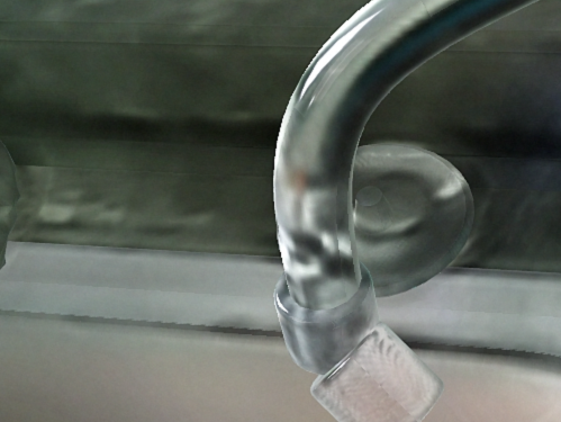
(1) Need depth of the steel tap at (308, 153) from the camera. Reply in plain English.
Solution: The distance from the camera to the steel tap at (308, 153) is 38.5cm.
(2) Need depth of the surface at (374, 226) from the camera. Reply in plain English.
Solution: The distance from the camera to the surface at (374, 226) is 62.4cm.
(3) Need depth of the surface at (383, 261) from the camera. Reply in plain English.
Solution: The distance from the camera to the surface at (383, 261) is 61.7cm.
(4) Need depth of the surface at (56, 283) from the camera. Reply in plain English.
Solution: The distance from the camera to the surface at (56, 283) is 64.7cm.
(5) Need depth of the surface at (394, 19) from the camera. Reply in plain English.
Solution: The distance from the camera to the surface at (394, 19) is 37.1cm.
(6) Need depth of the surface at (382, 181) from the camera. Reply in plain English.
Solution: The distance from the camera to the surface at (382, 181) is 64.3cm.
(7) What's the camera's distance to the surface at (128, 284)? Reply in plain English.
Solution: The range from the camera to the surface at (128, 284) is 63.9cm.
